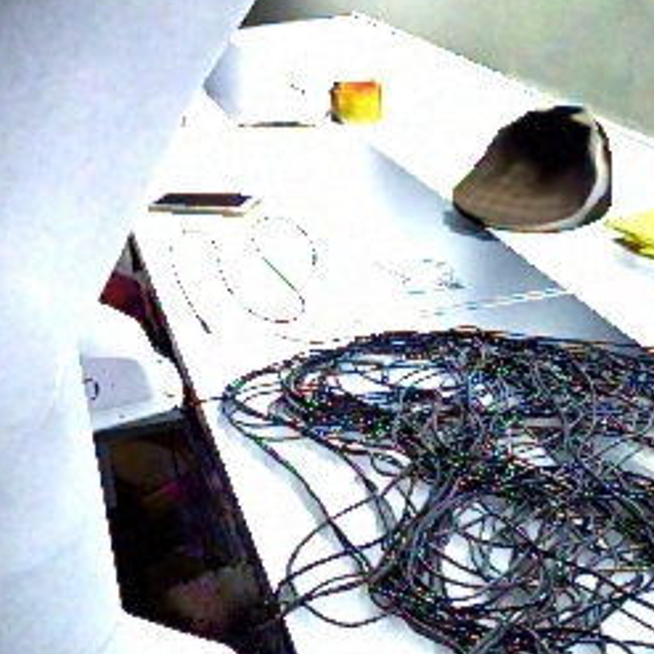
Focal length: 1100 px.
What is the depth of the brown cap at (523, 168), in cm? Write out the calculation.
Real span: about 18.7 cm
Opposite edges: (471, 168), (613, 168)
Span in the image = 613 - 471 = 142 px
Depth = focal length * real span / span in the image = 1100 * 18.7 / 142 = 144.9 cm
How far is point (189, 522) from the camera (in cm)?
154.9
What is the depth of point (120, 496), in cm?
155.7
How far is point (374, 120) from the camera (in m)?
1.935
